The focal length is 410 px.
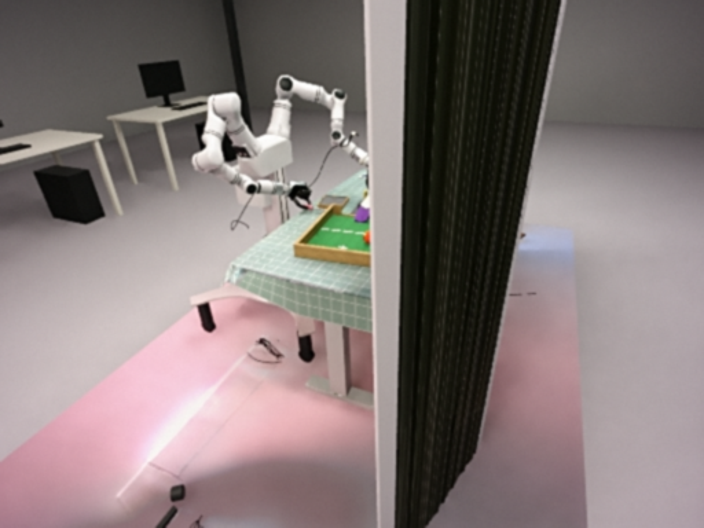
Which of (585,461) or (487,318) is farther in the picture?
(585,461)

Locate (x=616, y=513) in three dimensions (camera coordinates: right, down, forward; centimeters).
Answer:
(89.4, 84.3, 137.9)

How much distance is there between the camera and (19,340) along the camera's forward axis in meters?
2.266

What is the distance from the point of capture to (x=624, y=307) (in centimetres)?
235.1

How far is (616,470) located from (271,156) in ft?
6.077

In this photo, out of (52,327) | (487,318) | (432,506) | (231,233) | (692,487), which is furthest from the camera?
(231,233)

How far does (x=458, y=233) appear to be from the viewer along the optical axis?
818mm

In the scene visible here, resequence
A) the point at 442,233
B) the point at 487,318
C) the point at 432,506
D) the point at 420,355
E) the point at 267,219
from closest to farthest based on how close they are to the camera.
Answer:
the point at 442,233 < the point at 420,355 < the point at 487,318 < the point at 432,506 < the point at 267,219

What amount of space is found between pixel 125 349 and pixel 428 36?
2.215m

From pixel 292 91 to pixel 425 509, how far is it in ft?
5.793

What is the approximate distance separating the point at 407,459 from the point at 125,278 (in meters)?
2.494

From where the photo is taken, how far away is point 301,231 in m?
1.688

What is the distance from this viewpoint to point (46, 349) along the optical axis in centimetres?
219.0

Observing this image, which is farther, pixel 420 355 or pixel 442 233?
pixel 420 355

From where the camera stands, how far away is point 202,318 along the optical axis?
7.259ft

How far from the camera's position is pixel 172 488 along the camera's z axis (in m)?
1.450

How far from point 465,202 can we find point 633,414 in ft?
5.019

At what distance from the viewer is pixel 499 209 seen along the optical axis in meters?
0.958

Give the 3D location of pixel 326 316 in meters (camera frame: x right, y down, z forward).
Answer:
(-0.085, 0.177, 1.366)

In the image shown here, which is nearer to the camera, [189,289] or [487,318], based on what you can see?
[487,318]

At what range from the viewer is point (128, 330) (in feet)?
7.577

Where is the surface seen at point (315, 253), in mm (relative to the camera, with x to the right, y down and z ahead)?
(-131, -37, 1467)

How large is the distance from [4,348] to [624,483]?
2.973 m
